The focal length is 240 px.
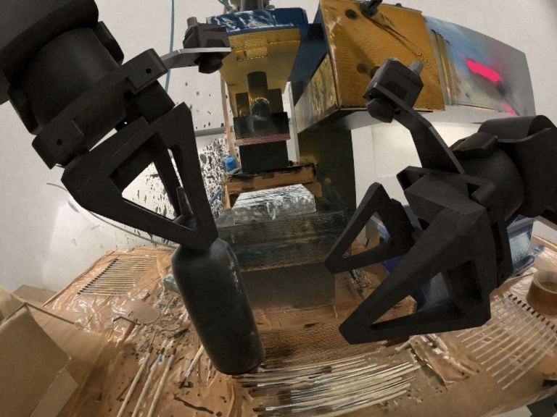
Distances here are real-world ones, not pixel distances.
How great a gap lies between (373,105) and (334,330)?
0.830 ft

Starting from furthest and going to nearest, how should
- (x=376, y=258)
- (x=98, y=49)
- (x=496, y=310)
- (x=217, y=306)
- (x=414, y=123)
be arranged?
(x=496, y=310)
(x=376, y=258)
(x=217, y=306)
(x=414, y=123)
(x=98, y=49)

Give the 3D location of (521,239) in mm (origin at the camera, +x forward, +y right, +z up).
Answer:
(333, 526, -68)

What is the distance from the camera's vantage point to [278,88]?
37.3 cm

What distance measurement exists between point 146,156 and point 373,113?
121mm

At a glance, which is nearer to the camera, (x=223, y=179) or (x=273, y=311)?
(x=273, y=311)

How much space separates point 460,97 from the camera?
21.5cm

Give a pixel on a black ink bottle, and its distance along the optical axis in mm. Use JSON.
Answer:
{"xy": [212, 282], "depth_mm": 138}

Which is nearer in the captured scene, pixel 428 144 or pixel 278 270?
pixel 428 144

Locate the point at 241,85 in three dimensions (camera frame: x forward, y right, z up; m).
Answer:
(0.337, -0.057, 0.189)

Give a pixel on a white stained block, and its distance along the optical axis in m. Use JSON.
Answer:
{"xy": [252, 210], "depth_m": 0.263}

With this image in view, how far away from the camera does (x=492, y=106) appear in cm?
21.7

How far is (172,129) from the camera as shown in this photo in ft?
0.33

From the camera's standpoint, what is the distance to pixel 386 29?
0.609 feet

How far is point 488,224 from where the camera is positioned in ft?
0.24

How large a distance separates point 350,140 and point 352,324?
0.48 meters

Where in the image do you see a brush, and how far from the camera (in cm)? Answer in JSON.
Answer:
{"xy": [336, 387], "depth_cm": 22.8}

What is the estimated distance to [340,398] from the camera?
213 millimetres

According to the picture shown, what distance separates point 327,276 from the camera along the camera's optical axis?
28.5 cm

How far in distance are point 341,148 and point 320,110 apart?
266 millimetres
